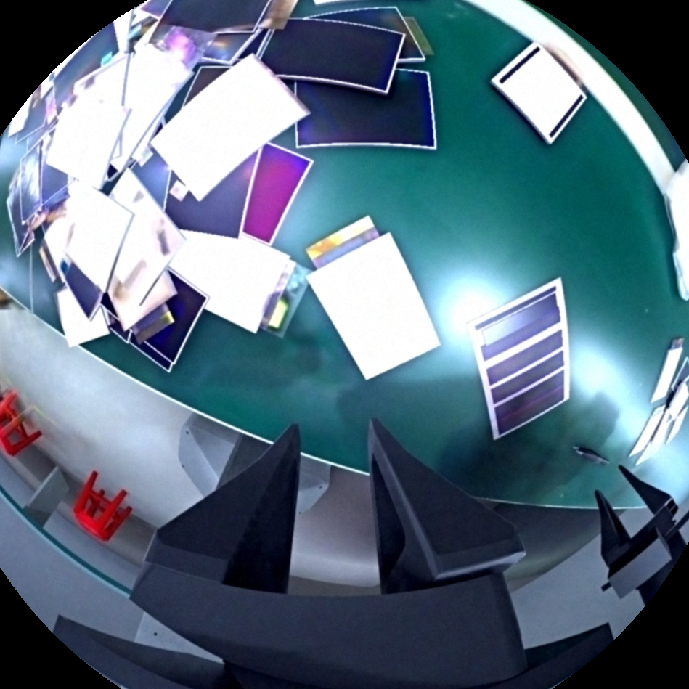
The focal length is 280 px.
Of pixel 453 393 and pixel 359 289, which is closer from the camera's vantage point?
pixel 359 289

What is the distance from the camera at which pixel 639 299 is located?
0.411 feet

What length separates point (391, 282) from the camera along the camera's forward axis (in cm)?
12.7

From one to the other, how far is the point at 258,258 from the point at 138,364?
11.6 centimetres

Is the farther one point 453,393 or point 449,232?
point 453,393

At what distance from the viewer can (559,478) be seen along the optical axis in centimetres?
20.1

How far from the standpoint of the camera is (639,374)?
0.15 metres

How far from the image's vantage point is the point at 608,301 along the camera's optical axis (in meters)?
0.13

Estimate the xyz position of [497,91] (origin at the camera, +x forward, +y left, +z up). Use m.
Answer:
(0.085, -0.081, 0.133)

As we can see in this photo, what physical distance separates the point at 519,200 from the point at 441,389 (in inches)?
4.57

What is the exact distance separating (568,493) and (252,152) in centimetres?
42.1

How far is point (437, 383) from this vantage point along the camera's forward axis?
153mm

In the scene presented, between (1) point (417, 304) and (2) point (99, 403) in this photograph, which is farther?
(2) point (99, 403)

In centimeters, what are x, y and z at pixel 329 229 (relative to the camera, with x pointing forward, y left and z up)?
(12.0, 0.7, 5.4)

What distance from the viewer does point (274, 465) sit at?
0.07m

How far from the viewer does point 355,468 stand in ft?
0.59

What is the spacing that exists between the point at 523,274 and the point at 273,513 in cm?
16.5
